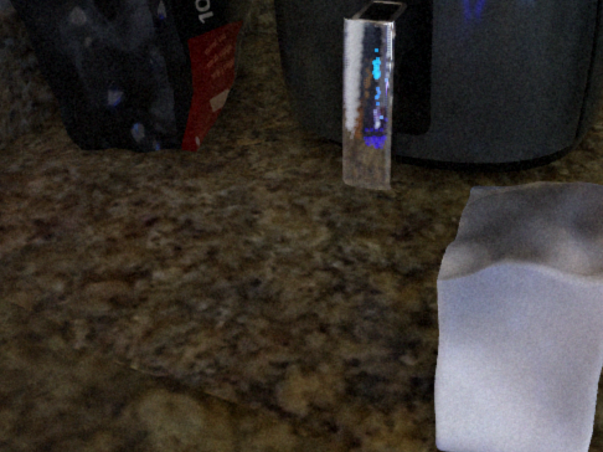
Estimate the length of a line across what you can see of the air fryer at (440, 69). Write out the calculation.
True span ~ 23.7 cm
Opposite edges: (280, 60), (586, 78)
Apparent span = sqrt((586 - 280)**2 + (78 - 60)**2) = 307 px
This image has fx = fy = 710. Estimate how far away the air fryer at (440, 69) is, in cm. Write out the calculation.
Depth = focal length * true span / apparent span = 710 * 23.7 / 307 = 54.8 cm
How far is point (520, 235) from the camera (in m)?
0.308
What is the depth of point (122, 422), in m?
0.379
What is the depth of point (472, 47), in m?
0.492
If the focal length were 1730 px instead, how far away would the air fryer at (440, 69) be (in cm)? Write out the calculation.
Depth = focal length * true span / apparent span = 1730 * 23.7 / 307 = 133.6 cm
